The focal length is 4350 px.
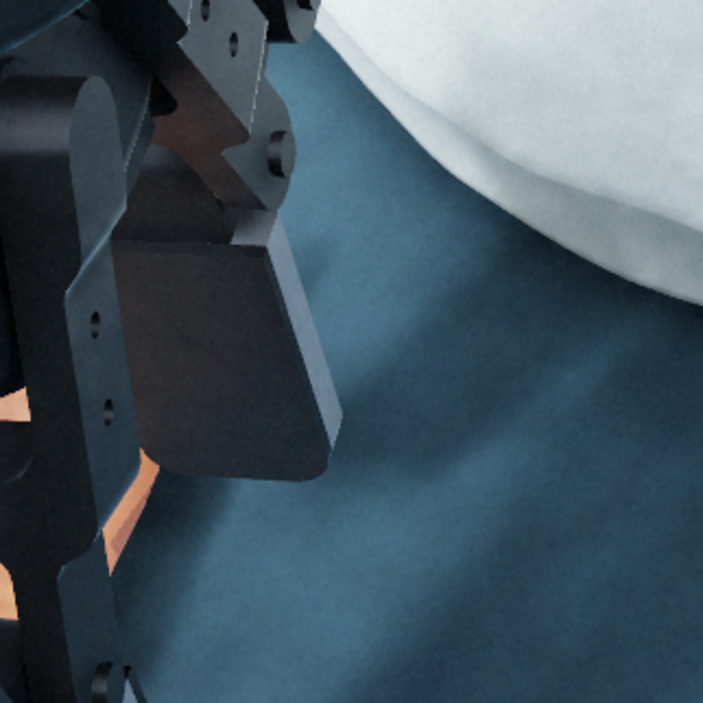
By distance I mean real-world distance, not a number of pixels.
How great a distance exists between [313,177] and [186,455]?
6.6cm

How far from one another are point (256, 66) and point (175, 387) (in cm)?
5.5

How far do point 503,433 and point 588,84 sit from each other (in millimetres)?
41

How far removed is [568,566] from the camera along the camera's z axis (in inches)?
18.85

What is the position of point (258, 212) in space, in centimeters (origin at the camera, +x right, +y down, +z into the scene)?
(-1.0, -1.5, 45.8)

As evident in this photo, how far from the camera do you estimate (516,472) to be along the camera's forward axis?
492 millimetres

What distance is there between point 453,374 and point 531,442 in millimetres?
17

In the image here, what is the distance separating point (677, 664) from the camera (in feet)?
1.519

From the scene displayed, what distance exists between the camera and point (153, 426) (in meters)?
0.481

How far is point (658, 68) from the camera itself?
1.600 feet

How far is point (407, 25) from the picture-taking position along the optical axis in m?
0.514

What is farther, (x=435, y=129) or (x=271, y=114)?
(x=435, y=129)

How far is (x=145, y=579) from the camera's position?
50.4 cm

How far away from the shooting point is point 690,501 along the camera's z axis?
47.8 cm

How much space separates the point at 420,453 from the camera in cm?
50.0

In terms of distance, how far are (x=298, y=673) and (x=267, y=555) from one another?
0.063 feet

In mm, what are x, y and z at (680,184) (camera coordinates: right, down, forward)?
(36, -18, 477)

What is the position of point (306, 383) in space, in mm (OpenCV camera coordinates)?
(-5, 3, 469)

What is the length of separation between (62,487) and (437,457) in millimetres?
110
